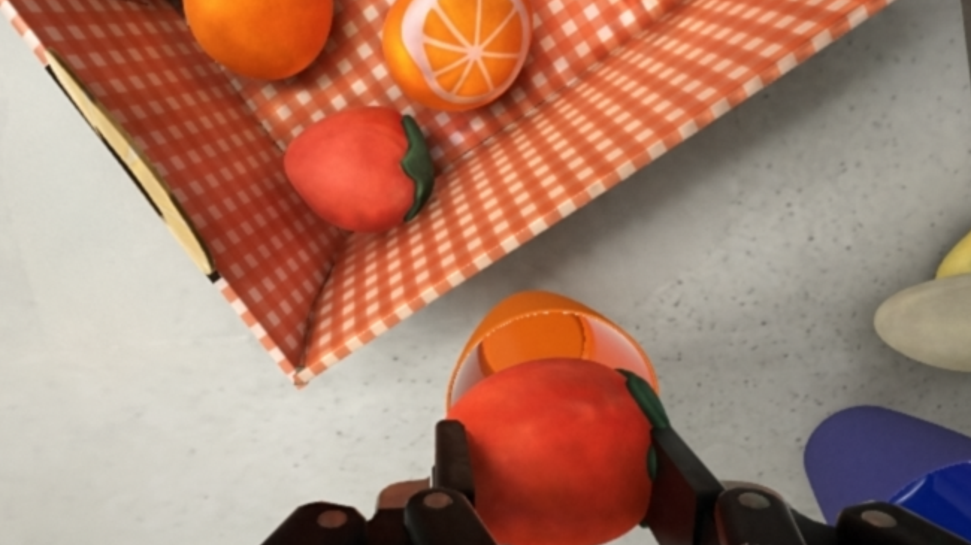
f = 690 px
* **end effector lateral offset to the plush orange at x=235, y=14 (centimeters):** left: 10
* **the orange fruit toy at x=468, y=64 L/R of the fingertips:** left
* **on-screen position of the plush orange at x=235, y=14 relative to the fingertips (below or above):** above
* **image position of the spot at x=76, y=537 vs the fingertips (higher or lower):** lower
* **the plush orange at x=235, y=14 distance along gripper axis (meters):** 0.11
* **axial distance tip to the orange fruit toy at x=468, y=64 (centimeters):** 12
